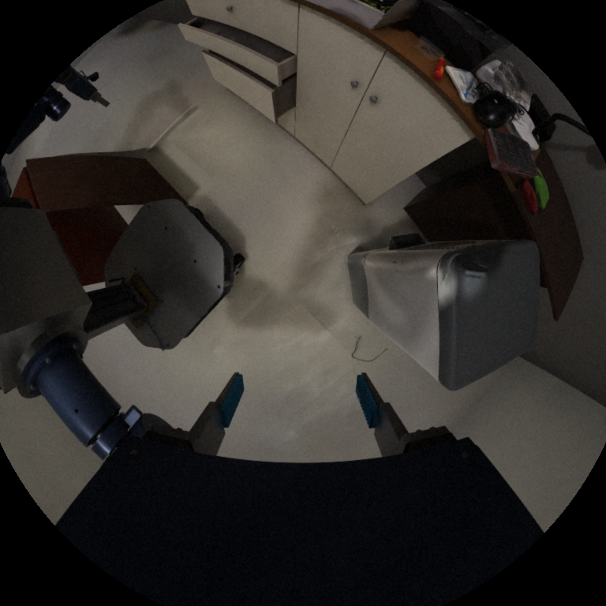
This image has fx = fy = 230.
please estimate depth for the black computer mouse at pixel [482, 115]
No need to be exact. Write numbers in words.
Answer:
Twenty-four centimetres
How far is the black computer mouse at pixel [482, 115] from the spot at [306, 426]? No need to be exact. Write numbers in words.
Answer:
One hundred seventy-five centimetres
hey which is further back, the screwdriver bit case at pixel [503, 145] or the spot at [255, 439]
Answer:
The spot at [255, 439]
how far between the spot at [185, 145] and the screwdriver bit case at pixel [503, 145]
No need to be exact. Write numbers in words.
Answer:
One hundred fifty-one centimetres
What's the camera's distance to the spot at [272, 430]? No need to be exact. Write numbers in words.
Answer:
One hundred forty-five centimetres
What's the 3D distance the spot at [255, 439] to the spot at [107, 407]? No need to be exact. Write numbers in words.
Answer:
One hundred fifty centimetres
